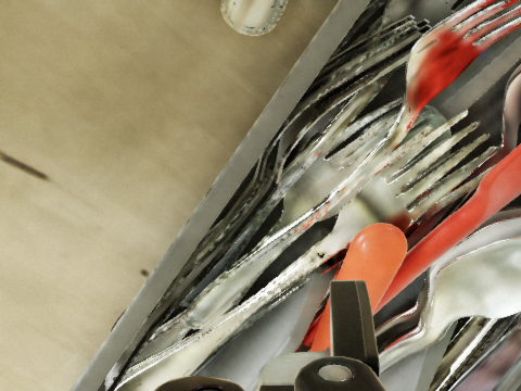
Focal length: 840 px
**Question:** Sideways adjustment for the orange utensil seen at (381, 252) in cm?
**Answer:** To be in line with the orange utensil seen at (381, 252), the fingertips should slide 0.4 cm left.

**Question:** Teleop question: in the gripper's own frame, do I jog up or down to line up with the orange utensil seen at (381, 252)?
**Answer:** In gripper coordinates, pointing straight at the orange utensil seen at (381, 252) requires the gripper to move down.

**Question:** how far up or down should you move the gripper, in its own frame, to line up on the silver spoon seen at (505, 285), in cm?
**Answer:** The gripper's vertical error to the silver spoon seen at (505, 285), expressed in its own frame, is 6.1 cm down.

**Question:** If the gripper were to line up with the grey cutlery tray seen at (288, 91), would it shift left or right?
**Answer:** Horizontally, the grey cutlery tray seen at (288, 91) is offset from the gripper to the left.

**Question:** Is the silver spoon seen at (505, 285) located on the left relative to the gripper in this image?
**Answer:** no

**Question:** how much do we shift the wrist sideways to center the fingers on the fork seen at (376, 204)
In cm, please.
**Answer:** To line the gripper up with the fork seen at (376, 204), it needs to move 0.4 cm left.

